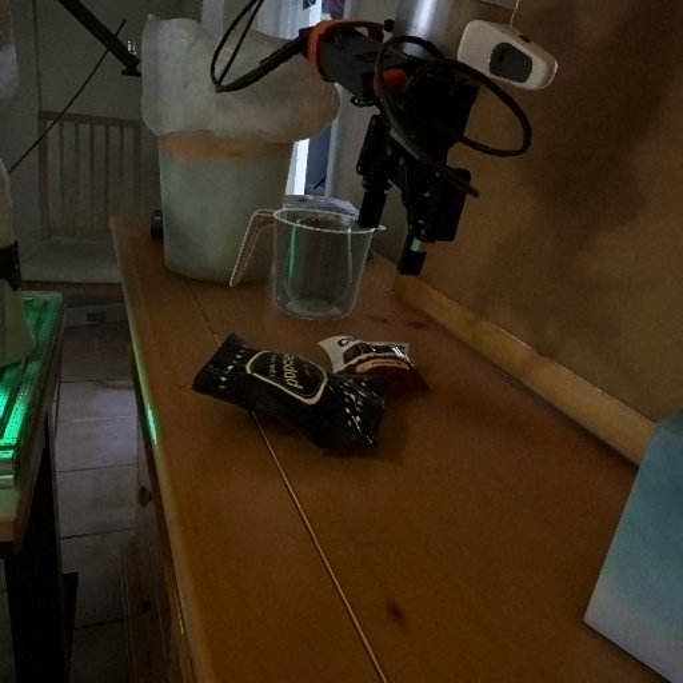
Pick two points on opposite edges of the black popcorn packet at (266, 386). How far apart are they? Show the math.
Actual size ≈ 15.5 cm
Opposite edges: (201, 368), (381, 420)
Size in pixels = √((381 - 201)² + (420 - 368)²) = 187 px
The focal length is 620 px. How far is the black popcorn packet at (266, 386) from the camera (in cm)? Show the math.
Depth = focal length · actual size / size in pixels = 620 · 15.5 / 187 = 51.4 cm
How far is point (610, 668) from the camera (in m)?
0.331
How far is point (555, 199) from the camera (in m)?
0.646
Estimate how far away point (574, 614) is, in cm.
36.5
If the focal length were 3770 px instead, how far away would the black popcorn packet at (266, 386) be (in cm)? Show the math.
Depth = focal length · actual size / size in pixels = 3770 · 15.5 / 187 = 312.5 cm
